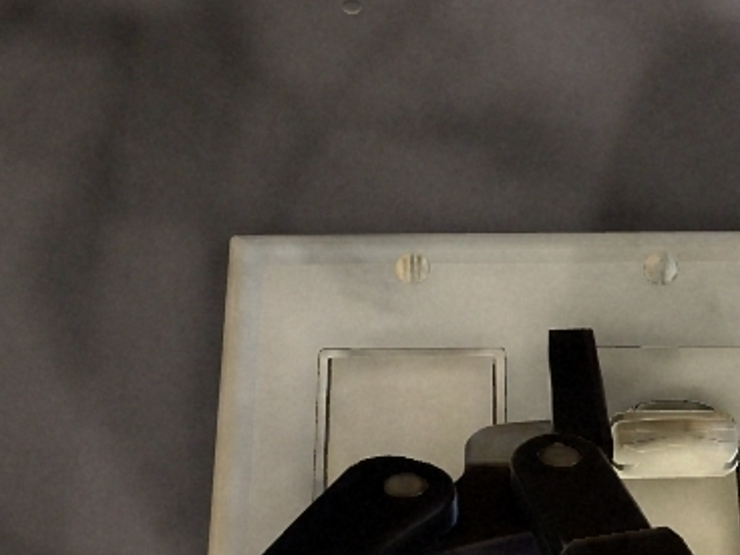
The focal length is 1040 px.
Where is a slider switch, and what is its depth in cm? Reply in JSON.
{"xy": [636, 443], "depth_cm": 17.4}
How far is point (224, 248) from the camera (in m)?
0.199
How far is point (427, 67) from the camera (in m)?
0.210
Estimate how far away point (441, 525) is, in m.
0.115
